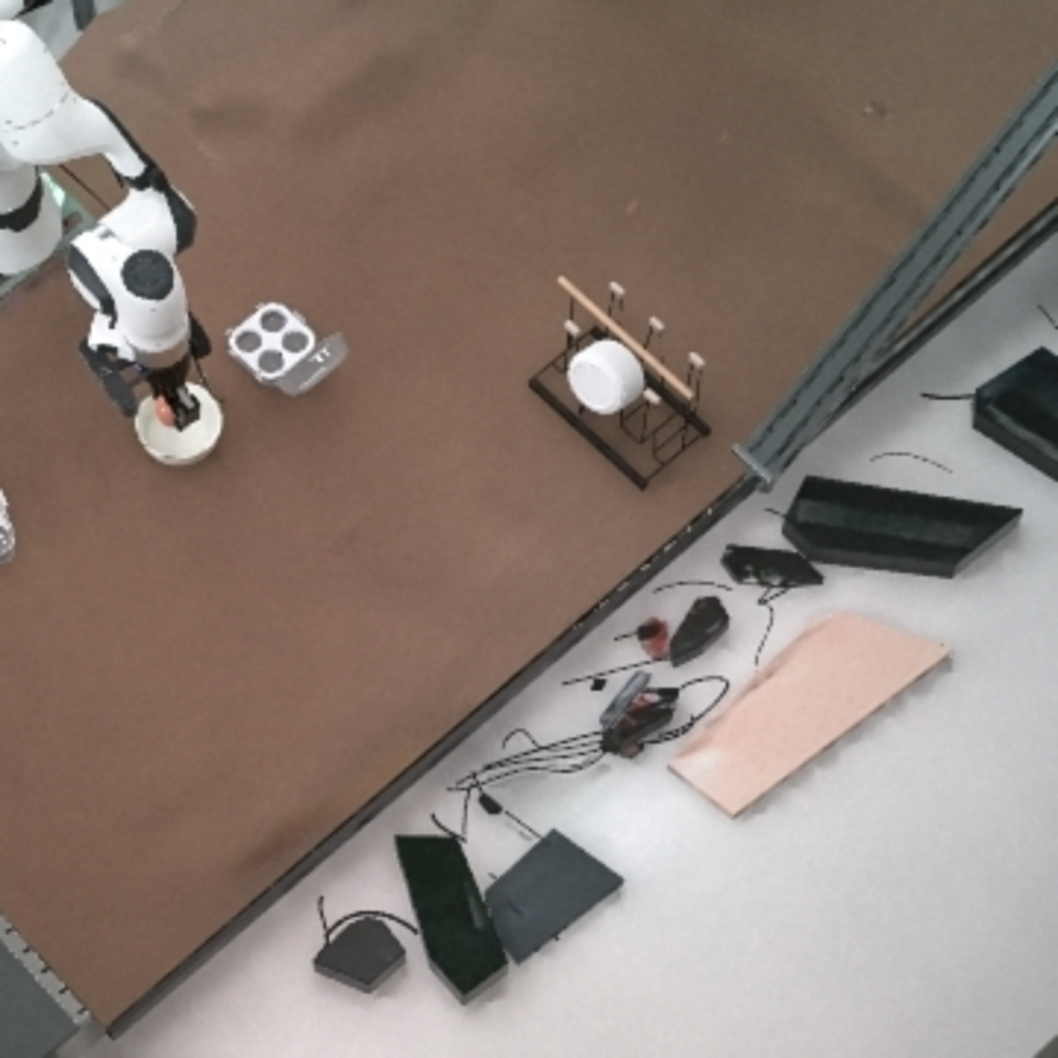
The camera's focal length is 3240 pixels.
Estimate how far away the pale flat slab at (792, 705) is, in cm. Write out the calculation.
Physical span ≈ 36.4 cm
Opposite edges: (687, 785), (896, 628)
Span in pixels = √((896 − 687)² + (785 − 628)²) = 261 px
Depth = focal length × physical span ÷ span in pixels = 3240 × 36.4 ÷ 261 = 451.9 cm
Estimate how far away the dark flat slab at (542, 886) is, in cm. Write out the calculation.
Physical span ≈ 11.2 cm
Opposite edges: (520, 858), (572, 925)
Span in pixels = √((572 − 520)² + (925 − 858)²) = 85 px
Depth = focal length × physical span ÷ span in pixels = 3240 × 11.2 ÷ 85 = 426.9 cm
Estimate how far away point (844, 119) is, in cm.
462.8
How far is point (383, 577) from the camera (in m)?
4.384
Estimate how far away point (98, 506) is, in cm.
447.2
